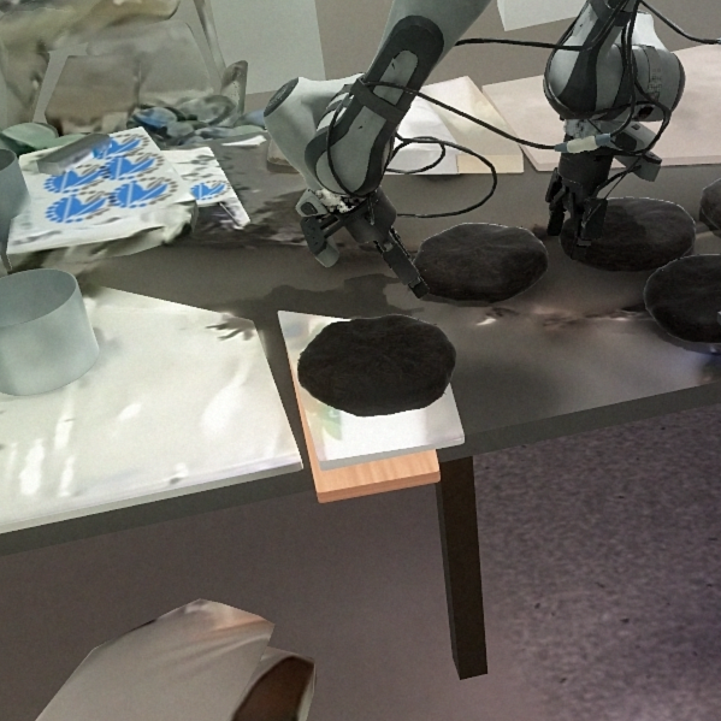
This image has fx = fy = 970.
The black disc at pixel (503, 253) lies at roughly 1.47 m from the camera.
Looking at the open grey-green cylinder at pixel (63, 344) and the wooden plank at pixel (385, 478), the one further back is the open grey-green cylinder.
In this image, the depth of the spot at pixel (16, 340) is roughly 1.30 m.
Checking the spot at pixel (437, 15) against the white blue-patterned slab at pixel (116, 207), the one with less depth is the spot at pixel (437, 15).
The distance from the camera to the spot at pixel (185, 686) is 1.10 m.
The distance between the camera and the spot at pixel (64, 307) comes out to 1.32 m.
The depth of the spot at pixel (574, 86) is 1.22 m.
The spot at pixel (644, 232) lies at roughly 1.47 m from the camera.
